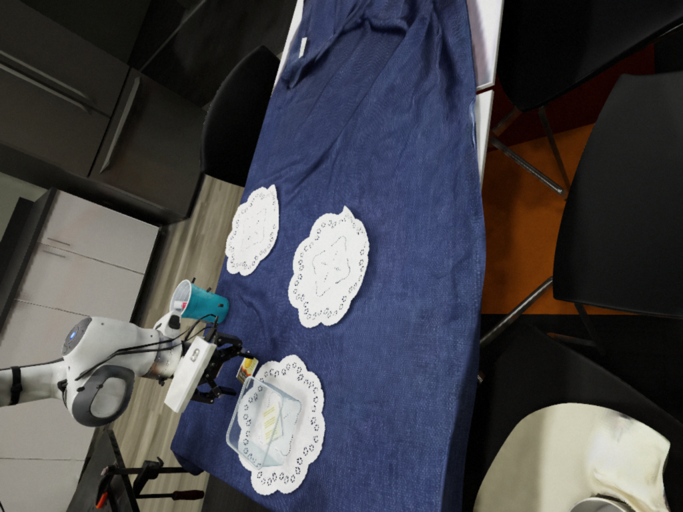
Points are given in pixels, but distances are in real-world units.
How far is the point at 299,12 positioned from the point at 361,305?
3.601 ft

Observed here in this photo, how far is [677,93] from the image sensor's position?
31.33 inches

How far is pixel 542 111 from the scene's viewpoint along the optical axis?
0.998m

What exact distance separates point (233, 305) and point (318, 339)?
0.348 m

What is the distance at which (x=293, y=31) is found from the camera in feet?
4.654

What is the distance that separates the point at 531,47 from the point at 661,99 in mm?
372

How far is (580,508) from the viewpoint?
2.054 feet

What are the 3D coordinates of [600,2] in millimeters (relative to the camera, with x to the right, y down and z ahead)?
(596, -584, 1018)

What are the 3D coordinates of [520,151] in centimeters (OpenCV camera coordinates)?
(62.3, -36.3, 153.8)

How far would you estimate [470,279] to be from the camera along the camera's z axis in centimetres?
65.3

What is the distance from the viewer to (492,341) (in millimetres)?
1385

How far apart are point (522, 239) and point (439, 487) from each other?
40.11 inches

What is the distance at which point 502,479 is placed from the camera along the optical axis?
0.762 meters

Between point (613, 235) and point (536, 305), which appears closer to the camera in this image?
point (613, 235)

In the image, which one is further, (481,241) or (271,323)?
(271,323)

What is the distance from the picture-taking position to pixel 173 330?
84.9 cm

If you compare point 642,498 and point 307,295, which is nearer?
point 642,498
